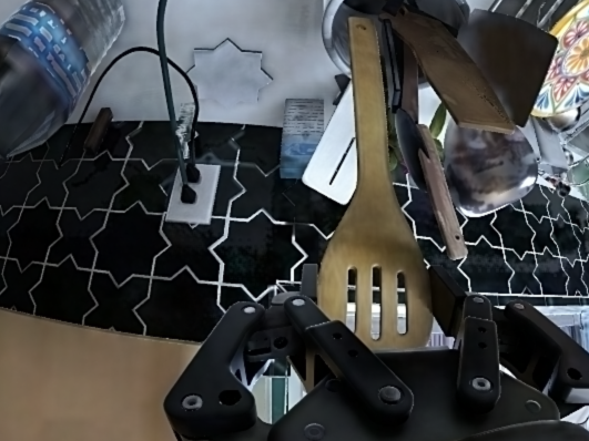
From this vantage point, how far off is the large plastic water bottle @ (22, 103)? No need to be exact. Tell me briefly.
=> Its depth is about 22 cm.
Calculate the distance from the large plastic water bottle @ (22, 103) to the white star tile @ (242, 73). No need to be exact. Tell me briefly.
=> Just about 34 cm.
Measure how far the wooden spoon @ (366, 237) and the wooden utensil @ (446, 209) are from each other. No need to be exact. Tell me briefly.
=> Straight line: 13 cm.
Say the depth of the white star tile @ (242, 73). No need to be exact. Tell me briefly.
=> Roughly 48 cm.
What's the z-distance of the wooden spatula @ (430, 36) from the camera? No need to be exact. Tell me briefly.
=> Around 23 cm.
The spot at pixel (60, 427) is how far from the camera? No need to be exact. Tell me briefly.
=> Estimated at 10 cm.
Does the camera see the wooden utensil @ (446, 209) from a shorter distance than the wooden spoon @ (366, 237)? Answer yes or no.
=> No.
